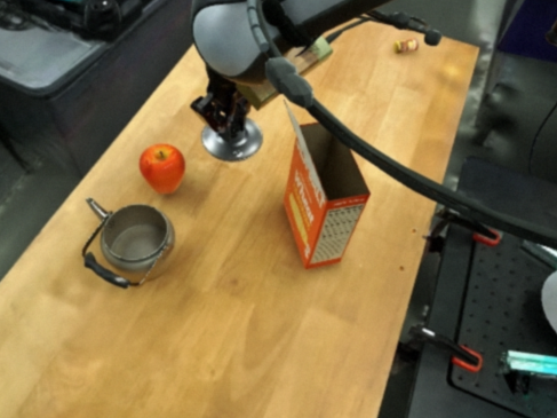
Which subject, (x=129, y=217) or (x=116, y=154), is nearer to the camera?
(x=129, y=217)

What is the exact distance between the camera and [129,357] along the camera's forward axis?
66.4 cm

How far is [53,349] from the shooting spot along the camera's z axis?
2.161 feet

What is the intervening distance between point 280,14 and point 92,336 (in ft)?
1.78

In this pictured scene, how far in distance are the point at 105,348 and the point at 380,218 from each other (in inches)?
19.57

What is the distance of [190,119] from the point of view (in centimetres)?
91.8

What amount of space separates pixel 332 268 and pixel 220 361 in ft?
0.76

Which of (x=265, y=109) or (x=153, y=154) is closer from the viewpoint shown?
(x=153, y=154)

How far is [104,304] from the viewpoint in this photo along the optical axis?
27.65 inches

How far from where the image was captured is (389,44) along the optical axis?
1.10 metres

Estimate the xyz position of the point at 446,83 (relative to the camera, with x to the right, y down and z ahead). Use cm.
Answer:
(36.5, -27.4, 104.2)

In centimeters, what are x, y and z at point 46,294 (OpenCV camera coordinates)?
(-35.7, 13.2, 70.0)

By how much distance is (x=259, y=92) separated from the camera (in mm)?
515

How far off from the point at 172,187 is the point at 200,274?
0.16 meters

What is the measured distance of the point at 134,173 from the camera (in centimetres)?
83.6

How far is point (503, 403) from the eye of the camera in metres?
0.68

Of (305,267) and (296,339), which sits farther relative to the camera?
(305,267)

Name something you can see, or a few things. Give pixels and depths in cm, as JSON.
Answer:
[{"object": "silver lid", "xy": [233, 152], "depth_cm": 70.2}, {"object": "red cracker box", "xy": [320, 172], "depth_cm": 78.3}, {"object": "metal kettle", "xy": [137, 241], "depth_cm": 76.3}, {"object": "red apple", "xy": [170, 165], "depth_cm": 75.6}]
